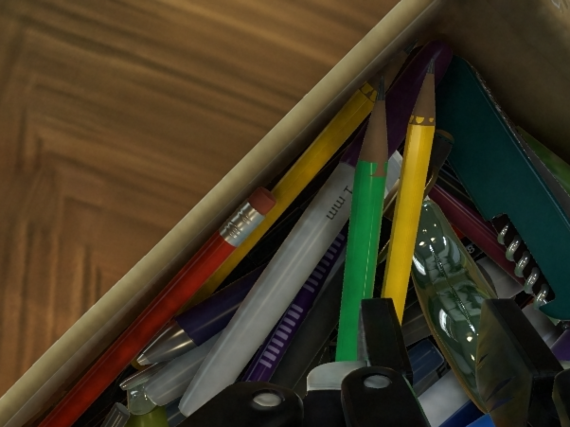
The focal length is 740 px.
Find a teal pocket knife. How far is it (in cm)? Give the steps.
Pixel: (501, 172)
Edge pixels: (479, 211), (549, 170)
Span in pixels = sqrt((549 - 479)^2 + (211 - 170)^2) = 81 px
Actual span: about 2.3 cm
Depth = focal length * actual span / span in pixels = 740 * 2.3 / 81 = 21.0 cm
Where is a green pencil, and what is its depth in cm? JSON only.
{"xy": [366, 205], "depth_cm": 19.6}
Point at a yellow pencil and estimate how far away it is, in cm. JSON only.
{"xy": [410, 197], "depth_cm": 20.1}
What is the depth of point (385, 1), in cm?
26.7
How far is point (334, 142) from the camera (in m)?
0.21
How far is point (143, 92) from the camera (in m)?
0.27
